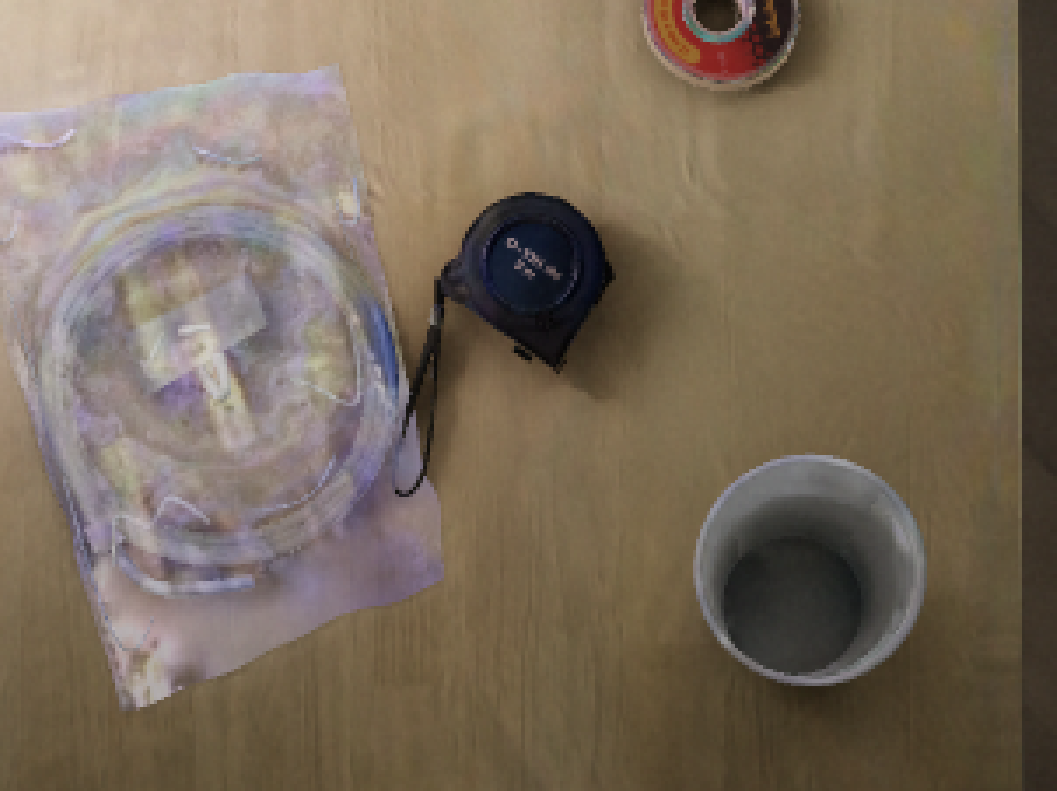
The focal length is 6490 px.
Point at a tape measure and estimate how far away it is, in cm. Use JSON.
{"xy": [523, 278], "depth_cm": 265.9}
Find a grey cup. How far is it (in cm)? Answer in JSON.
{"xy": [764, 558], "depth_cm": 266.3}
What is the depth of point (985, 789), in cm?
265.1
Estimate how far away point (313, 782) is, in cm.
266.3
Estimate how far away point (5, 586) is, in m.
2.681
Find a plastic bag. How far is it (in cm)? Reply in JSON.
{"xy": [222, 197], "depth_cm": 269.2}
